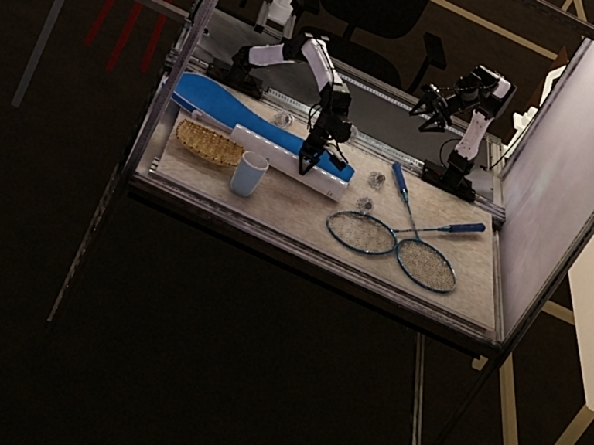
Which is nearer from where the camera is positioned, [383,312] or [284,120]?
[383,312]

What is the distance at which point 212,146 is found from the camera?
4.41m

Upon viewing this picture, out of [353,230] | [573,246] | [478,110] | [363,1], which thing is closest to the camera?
[573,246]

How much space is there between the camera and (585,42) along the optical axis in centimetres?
490.2

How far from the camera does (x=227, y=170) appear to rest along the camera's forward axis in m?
4.35

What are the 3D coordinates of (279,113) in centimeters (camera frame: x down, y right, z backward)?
(-35.5, -5.6, -473.0)

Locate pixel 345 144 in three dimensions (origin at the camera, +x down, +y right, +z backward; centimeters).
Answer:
(-25.8, 16.0, -484.5)

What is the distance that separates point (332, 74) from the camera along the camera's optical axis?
439.2cm

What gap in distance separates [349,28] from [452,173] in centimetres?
161.0

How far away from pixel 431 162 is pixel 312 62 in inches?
29.58

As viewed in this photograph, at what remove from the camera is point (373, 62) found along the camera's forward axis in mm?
6234

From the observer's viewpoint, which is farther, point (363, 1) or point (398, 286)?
point (363, 1)

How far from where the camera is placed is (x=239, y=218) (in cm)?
423.7

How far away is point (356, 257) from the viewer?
4.29 metres

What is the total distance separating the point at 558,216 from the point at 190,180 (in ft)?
3.70

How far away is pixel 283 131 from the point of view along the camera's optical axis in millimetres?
4639

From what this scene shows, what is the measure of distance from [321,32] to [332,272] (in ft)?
7.33
